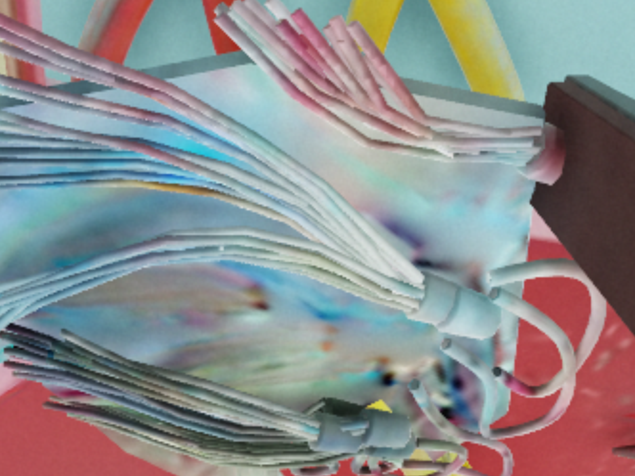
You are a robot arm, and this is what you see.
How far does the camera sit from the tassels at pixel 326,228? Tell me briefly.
9.6 cm.

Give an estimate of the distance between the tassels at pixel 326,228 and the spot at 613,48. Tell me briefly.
About 9.2 cm apart.

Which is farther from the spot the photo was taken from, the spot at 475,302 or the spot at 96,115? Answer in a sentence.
That would be the spot at 475,302.

